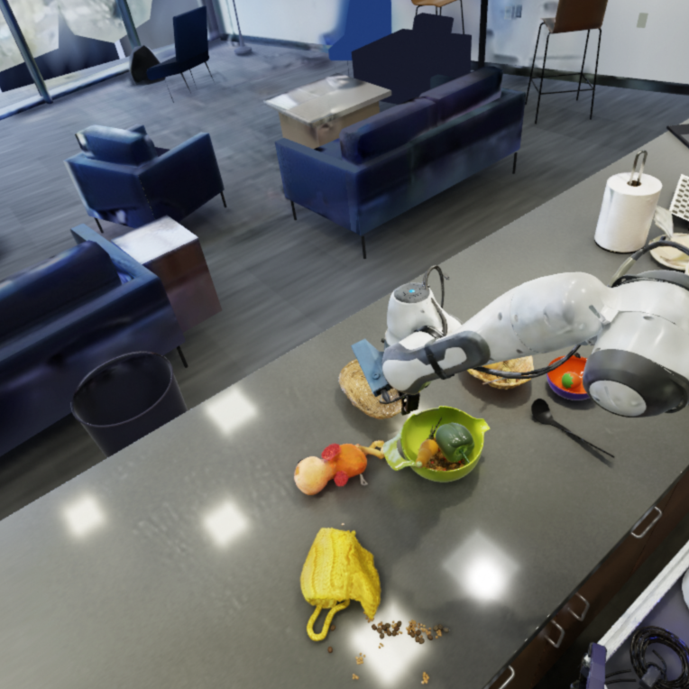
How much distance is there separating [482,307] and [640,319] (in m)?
1.015

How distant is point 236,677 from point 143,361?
134.2 centimetres

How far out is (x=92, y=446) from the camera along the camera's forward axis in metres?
2.657

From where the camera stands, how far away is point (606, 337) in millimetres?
699

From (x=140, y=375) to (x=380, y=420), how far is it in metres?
1.150

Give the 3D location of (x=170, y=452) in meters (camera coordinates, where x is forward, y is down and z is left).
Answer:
(1.406, 0.277, 0.447)

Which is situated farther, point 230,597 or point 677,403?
point 230,597

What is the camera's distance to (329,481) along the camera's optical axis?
1.288 meters

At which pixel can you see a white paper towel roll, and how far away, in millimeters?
[625, 210], 1716 millimeters

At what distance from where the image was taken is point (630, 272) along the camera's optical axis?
1.738 meters

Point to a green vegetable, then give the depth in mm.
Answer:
[452,444], 1221 mm

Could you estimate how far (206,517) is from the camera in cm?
125.3

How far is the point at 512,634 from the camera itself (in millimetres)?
1001

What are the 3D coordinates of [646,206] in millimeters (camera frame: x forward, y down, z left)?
(1697, -427, -938)

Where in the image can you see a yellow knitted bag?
(341,563)

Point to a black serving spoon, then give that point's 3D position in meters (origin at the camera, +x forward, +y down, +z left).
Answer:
(544, 411), at (1.361, 0.167, -0.497)

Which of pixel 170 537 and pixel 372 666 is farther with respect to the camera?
pixel 170 537

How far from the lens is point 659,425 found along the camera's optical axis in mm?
1302

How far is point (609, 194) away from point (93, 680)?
1859 mm

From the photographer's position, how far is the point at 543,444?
129.8 cm

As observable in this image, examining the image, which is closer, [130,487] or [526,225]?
[130,487]
